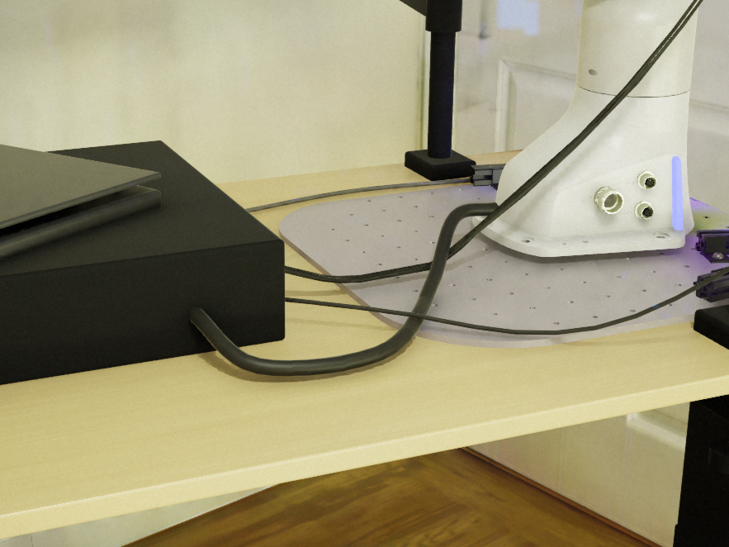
farther target (the spot at pixel (x=539, y=197), the spot at pixel (x=25, y=324)): the spot at pixel (x=539, y=197)
farther from lens, the spot at pixel (x=4, y=317) or the spot at pixel (x=693, y=94): the spot at pixel (x=693, y=94)
depth to the spot at pixel (x=186, y=340): 1.090 meters
